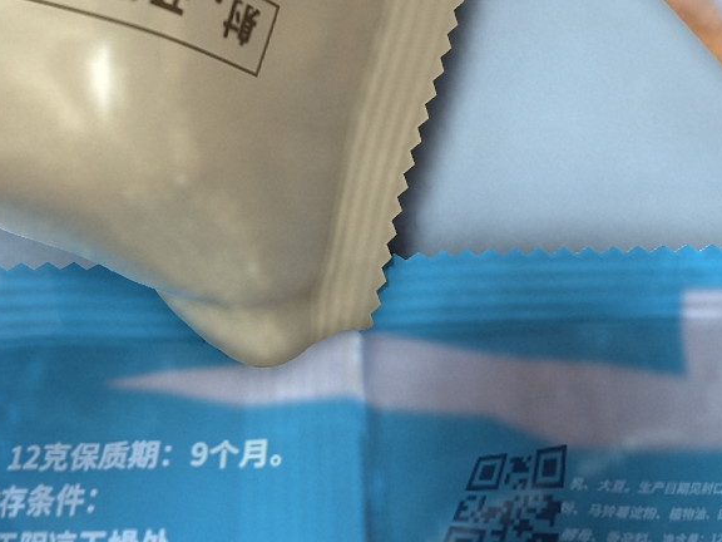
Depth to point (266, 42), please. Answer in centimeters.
About 9.2 centimeters.
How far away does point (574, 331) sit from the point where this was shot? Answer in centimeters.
About 10.8 centimeters from the camera.
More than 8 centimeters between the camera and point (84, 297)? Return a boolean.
true
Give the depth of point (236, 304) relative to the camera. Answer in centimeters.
Roughly 9.8 centimeters from the viewpoint.
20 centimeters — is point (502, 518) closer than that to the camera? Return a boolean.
true
